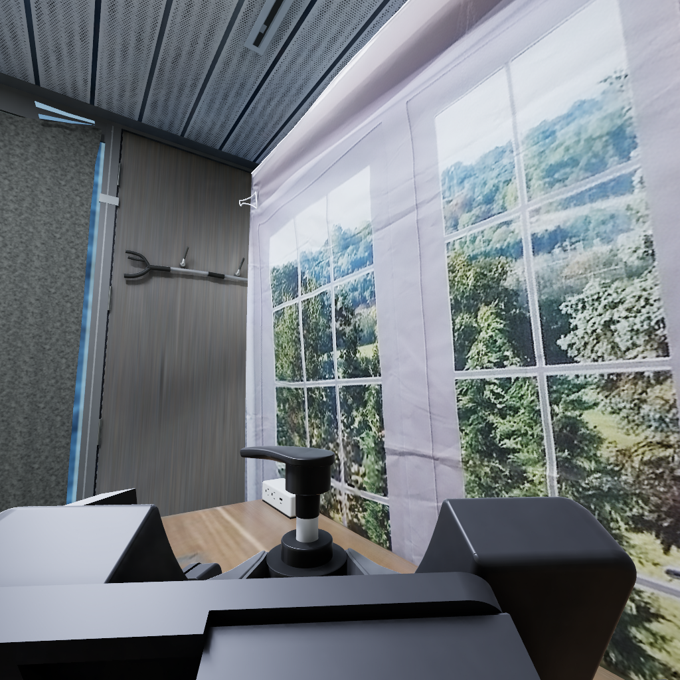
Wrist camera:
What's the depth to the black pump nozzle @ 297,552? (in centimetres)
12.8 cm or so.

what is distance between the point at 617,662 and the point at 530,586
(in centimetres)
About 49.1 cm, straight-line.

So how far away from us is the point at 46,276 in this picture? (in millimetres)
1619 mm from the camera.

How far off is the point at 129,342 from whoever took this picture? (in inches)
Estimated at 71.9 in.

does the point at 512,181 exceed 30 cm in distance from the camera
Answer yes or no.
yes

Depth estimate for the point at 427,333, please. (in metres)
That's 0.571 m.

